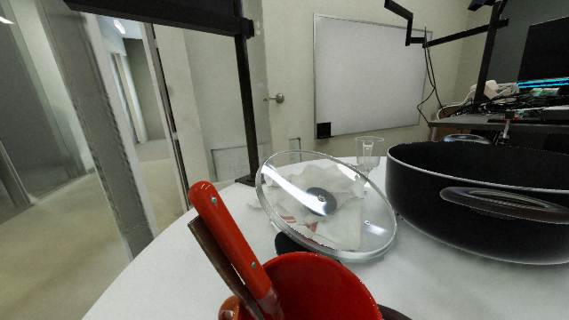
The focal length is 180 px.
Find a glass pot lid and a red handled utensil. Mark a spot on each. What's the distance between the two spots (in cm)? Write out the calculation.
Glass pot lid: at (296, 203), depth ≈ 30.1 cm
Red handled utensil: at (199, 190), depth ≈ 11.6 cm
Difference in the image plane ≈ 9.0 cm
Depth difference = 30.1 - 11.6 = 18.5 cm
Straight-line distance = √(difference in the image plane² + depth difference²) = √(9.0² + 18.5²) = 20.6 cm
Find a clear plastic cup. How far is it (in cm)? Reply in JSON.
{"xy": [373, 147], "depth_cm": 53.6}
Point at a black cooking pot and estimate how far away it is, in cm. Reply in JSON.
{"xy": [474, 212], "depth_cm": 21.3}
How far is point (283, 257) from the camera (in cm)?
14.9
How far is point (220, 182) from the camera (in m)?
1.59
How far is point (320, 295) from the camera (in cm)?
15.6
